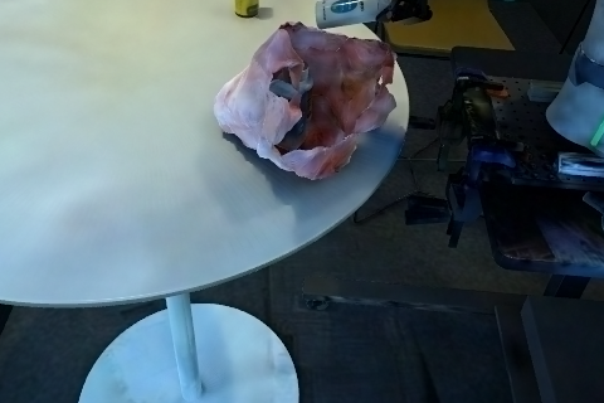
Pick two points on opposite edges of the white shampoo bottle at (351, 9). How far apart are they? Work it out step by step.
Physical size ≈ 9.5 cm
Edge pixels: (316, 15), (378, 5)
Apparent size = √((378 − 316)² + (15 − 5)²) = 63 px
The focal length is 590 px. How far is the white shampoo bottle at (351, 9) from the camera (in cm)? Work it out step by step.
Distance from the camera = focal length × physical size ÷ apparent size = 590 × 9.5 ÷ 63 = 89.0 cm
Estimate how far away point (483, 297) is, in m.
1.847
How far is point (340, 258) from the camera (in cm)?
208.2
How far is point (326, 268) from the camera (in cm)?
204.1
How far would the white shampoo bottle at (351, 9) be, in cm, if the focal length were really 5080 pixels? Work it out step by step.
Distance from the camera = focal length × physical size ÷ apparent size = 5080 × 9.5 ÷ 63 = 766.0 cm
